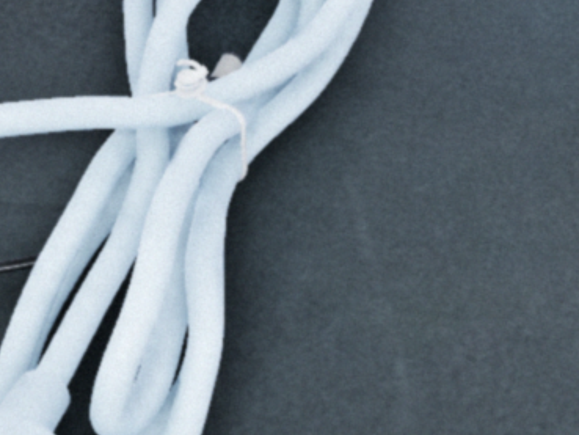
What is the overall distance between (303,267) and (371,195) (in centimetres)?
2.6

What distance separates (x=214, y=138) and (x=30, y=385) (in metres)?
0.067

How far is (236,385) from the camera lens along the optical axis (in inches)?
14.67

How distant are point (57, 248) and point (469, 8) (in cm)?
13.4

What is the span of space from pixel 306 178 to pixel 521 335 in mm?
62

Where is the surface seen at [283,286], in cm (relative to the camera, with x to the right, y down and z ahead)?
(-0.1, 1.5, 38.8)

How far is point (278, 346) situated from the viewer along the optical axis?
0.379 metres

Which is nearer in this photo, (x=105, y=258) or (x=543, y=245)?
(x=105, y=258)

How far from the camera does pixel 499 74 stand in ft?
1.409

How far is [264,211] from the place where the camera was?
1.313ft

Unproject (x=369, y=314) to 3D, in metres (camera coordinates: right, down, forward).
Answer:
(0.017, 0.021, 0.385)

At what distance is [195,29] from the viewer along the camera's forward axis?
1.419ft

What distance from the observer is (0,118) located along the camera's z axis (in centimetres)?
36.1

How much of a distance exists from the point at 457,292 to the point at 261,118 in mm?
59

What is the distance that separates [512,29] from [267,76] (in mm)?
78

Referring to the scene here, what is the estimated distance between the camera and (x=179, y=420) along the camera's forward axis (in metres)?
0.345

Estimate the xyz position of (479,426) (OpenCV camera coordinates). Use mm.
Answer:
(40, 44, 370)

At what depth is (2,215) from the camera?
1.297ft

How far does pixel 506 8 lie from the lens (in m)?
0.443
